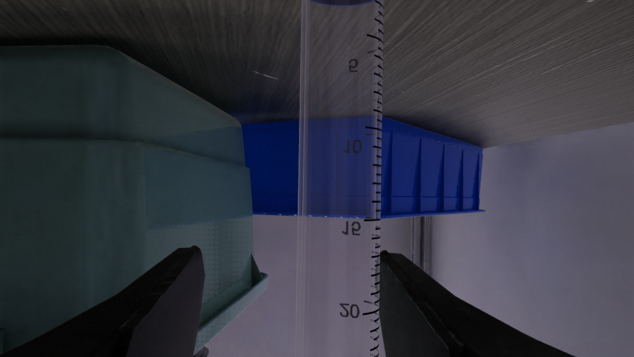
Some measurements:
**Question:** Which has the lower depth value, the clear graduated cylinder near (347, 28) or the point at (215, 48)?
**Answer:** clear graduated cylinder near (347, 28)

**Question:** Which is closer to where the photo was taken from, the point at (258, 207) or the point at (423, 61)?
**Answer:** point at (423, 61)

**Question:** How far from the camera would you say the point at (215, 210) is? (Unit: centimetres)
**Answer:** 35.1

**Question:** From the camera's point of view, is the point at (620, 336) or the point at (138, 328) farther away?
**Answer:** point at (620, 336)

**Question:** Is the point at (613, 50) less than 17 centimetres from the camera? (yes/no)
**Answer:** No.

